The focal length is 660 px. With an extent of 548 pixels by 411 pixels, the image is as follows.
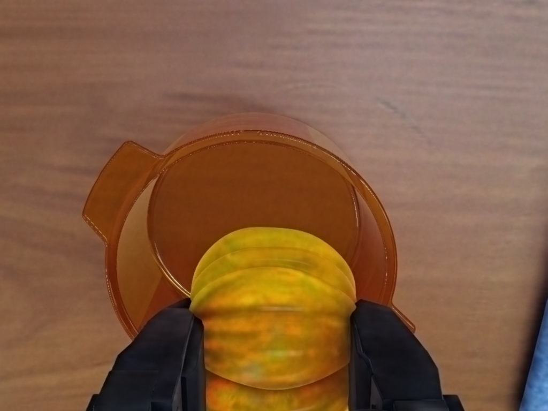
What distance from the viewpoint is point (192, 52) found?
212mm

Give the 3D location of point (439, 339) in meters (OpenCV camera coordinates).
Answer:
(0.062, 0.050, 0.248)

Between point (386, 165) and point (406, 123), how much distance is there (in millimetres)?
15

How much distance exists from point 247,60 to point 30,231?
0.319 ft

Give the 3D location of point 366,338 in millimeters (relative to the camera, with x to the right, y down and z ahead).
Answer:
(21, 31, 152)

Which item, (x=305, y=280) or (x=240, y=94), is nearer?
(x=305, y=280)

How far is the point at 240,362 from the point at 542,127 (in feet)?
0.440

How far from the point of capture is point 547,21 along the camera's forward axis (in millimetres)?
210

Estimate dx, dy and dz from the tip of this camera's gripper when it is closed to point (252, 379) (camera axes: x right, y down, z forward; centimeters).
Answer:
(-0.5, 0.5, -2.0)

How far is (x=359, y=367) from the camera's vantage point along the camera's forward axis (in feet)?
0.474

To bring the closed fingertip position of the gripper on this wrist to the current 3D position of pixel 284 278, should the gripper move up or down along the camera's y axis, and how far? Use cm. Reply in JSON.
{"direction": "up", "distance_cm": 1.9}

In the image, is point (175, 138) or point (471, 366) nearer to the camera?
point (175, 138)

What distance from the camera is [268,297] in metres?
0.155

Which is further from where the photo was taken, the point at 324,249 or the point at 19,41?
the point at 19,41

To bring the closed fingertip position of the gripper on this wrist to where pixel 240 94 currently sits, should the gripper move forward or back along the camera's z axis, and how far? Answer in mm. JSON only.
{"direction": "forward", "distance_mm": 41}

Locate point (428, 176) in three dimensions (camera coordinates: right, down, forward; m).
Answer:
(0.053, -0.010, 0.227)

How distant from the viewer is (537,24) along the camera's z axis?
21.0cm

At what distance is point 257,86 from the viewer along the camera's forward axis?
0.709 feet

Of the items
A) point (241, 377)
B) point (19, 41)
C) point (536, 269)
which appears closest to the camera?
point (241, 377)

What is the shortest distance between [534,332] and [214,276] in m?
0.143

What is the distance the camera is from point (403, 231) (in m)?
0.234

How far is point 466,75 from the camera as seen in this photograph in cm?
21.5

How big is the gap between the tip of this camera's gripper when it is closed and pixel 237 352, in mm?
24

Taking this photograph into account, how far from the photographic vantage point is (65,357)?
0.819ft

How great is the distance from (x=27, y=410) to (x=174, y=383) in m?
0.152

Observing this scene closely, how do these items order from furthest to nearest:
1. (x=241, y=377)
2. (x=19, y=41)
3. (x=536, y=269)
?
(x=536, y=269) → (x=19, y=41) → (x=241, y=377)

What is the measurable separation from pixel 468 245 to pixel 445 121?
47 mm
